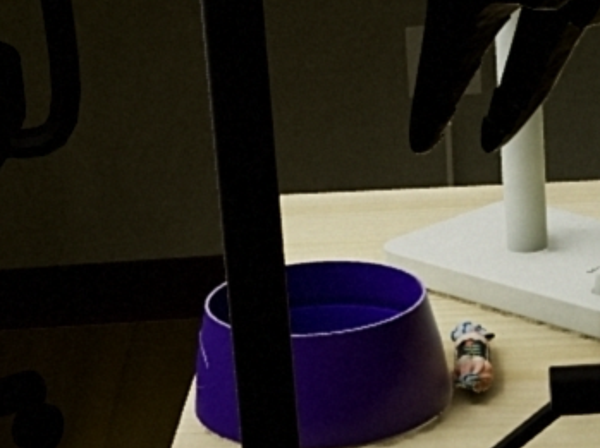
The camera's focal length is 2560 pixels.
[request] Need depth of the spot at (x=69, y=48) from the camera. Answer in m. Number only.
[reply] 2.362
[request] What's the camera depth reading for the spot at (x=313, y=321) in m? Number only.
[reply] 0.974
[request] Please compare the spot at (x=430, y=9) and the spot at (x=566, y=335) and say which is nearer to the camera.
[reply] spot at (x=430, y=9)
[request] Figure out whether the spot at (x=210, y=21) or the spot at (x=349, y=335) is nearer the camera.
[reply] spot at (x=210, y=21)
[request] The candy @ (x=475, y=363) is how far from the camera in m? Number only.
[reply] 0.931
